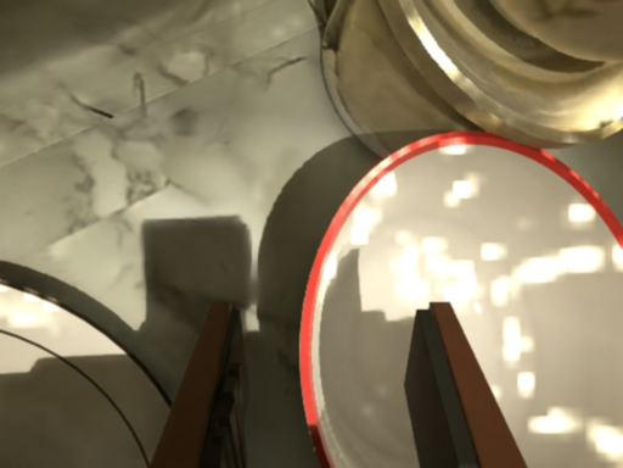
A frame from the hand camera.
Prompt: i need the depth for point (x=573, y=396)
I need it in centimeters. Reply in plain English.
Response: Point (x=573, y=396) is at a depth of 15.8 centimeters.

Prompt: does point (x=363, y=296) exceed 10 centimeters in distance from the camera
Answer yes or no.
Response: Yes.

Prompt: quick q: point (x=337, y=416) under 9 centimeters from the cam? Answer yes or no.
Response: No.

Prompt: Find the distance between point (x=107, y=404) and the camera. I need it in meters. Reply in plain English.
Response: The depth of point (x=107, y=404) is 0.129 meters.

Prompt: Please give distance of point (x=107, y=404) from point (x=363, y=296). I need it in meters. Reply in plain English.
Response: From point (x=107, y=404) to point (x=363, y=296) it is 0.085 meters.

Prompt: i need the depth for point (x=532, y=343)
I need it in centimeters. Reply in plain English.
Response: Point (x=532, y=343) has a depth from the camera of 17.3 centimeters.

